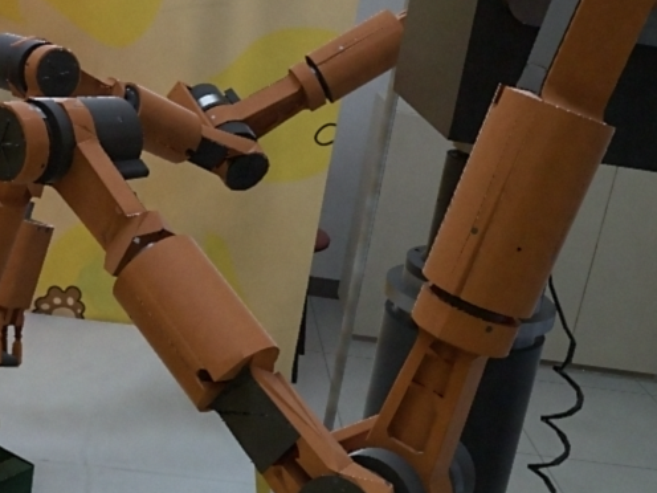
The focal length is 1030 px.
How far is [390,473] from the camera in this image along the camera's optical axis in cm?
57.7

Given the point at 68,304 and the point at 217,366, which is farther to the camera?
the point at 68,304

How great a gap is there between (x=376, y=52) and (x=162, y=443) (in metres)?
0.523

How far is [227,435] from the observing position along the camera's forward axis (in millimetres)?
1225

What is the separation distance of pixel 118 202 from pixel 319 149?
0.878 metres

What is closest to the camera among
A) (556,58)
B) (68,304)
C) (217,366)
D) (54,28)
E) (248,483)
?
(556,58)

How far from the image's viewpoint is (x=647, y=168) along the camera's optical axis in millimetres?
827

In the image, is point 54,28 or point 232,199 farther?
point 232,199

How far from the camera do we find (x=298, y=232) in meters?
1.519

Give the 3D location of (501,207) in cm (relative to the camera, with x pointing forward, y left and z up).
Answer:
(54.5, -9.1, 2.0)

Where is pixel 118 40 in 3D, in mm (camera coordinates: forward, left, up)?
(1412, 289, 283)

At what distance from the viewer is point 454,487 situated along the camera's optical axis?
624 mm

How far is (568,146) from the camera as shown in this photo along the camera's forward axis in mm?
536

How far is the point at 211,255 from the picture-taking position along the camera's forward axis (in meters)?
1.508

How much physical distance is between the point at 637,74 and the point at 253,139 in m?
0.525

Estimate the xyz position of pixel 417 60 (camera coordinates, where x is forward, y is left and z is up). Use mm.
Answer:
(959, -82, 172)

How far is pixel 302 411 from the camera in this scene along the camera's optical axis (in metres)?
0.580

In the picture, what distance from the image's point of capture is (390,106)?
1512mm

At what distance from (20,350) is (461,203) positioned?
53.7 cm

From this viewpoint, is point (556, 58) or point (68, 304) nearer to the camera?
point (556, 58)

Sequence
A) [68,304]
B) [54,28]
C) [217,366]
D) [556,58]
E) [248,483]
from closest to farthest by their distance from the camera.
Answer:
1. [556,58]
2. [217,366]
3. [248,483]
4. [54,28]
5. [68,304]

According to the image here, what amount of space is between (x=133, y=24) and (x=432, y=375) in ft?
3.161

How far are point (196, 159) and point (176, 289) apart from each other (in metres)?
0.565
